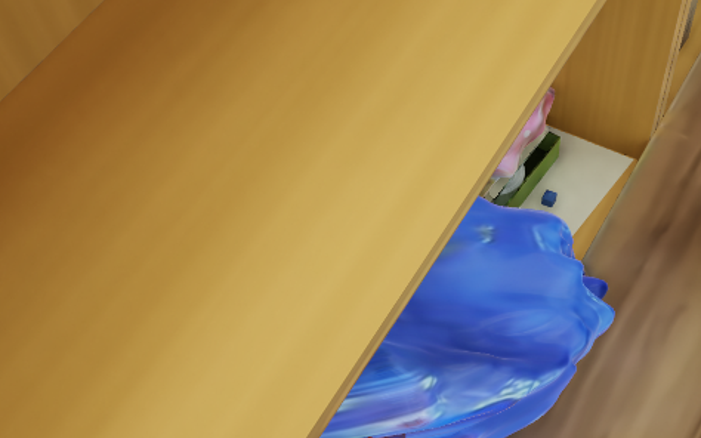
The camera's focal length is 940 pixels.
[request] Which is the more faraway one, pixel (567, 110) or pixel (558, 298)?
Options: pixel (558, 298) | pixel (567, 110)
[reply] pixel (567, 110)
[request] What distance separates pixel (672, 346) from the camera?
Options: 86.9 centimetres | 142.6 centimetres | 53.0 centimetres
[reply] 86.9 centimetres
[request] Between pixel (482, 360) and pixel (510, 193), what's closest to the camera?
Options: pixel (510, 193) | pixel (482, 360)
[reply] pixel (482, 360)
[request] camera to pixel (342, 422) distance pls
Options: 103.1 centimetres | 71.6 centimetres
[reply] 71.6 centimetres
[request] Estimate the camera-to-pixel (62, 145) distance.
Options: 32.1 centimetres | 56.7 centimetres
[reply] 56.7 centimetres
